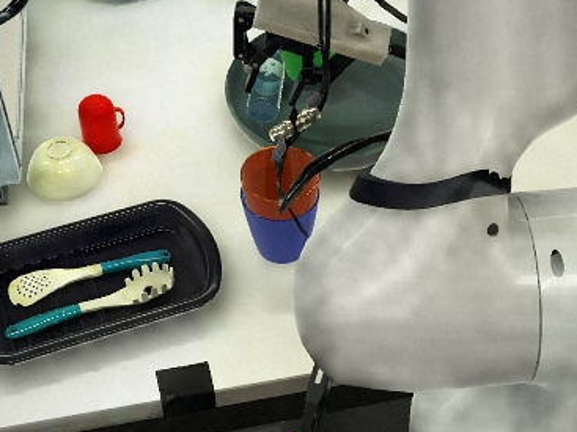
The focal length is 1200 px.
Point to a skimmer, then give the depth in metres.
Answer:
(137, 261), 1.214 metres

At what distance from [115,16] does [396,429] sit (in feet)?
2.31

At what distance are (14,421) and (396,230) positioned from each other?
58.7 centimetres

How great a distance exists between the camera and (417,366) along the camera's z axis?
0.64 metres

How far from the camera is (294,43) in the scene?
127.6 centimetres

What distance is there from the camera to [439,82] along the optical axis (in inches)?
24.47

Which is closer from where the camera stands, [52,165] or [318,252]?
[318,252]

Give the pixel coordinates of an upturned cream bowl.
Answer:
(82,172)

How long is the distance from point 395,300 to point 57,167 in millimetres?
724

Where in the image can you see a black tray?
[115,236]

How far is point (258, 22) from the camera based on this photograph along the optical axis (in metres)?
1.15

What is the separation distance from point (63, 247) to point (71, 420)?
20.1cm

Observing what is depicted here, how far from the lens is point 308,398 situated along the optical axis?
1.03 metres

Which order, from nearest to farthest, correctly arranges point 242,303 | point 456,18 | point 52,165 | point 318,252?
point 456,18, point 318,252, point 242,303, point 52,165

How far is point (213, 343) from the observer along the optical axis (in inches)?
45.39

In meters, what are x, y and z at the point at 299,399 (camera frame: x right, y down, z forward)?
(0.019, 0.314, 2.047)

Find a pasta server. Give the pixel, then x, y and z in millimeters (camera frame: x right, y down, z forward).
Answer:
(132, 291), at (-154, 75, 1194)

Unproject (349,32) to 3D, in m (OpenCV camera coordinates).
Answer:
(0.059, -0.178, 1.163)

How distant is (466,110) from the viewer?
613mm

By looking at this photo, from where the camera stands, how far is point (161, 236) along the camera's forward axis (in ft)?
4.10

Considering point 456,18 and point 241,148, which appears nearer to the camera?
point 456,18
